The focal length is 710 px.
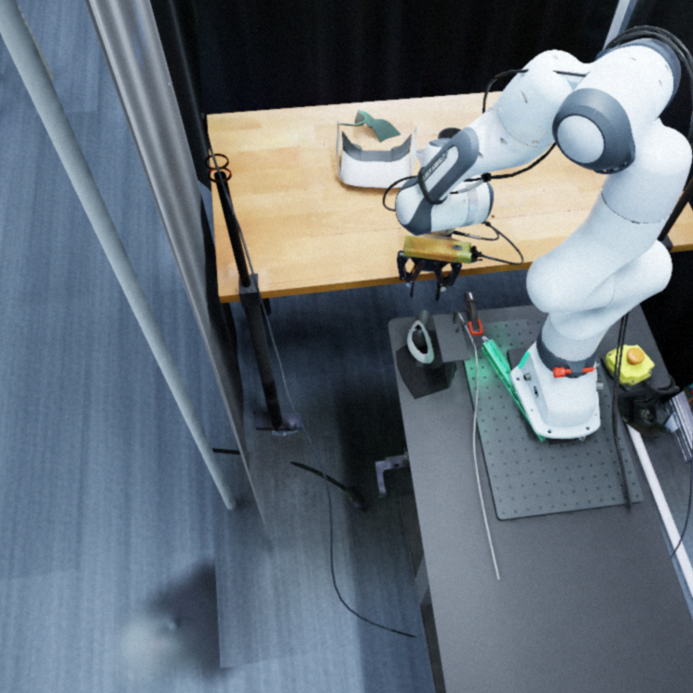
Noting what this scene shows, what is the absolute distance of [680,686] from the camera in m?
1.208

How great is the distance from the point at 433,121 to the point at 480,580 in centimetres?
122.3

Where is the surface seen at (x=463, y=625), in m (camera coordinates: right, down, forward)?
(0.215, 0.512, 1.270)

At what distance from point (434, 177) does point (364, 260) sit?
0.516 m

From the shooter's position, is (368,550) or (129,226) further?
(129,226)

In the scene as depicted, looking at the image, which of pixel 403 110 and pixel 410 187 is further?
pixel 403 110

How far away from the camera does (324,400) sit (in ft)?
8.073

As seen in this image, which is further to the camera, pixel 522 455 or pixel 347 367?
pixel 347 367

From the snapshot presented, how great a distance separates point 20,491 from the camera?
2302mm

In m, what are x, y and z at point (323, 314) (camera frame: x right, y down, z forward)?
(-0.082, -0.118, 2.647)

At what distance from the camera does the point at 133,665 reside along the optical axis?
6.646ft

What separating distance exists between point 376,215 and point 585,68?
2.686 ft

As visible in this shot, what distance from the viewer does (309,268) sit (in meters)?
1.677

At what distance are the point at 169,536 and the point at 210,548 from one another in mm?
135

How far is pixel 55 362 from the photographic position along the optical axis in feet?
8.353

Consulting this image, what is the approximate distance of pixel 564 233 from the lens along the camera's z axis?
1733 mm

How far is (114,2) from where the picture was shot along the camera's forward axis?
44.33 inches
